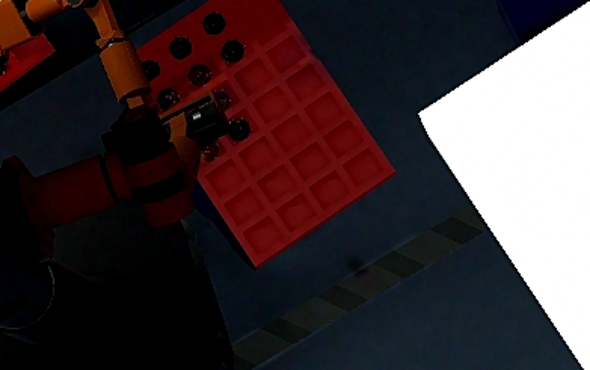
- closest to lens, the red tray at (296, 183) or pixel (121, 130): Pixel (121, 130).
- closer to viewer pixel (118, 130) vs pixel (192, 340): Pixel (118, 130).
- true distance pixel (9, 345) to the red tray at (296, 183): 0.67 m.
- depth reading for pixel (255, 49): 4.47 m.
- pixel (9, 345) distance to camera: 4.57 m.
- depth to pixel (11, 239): 3.43 m.
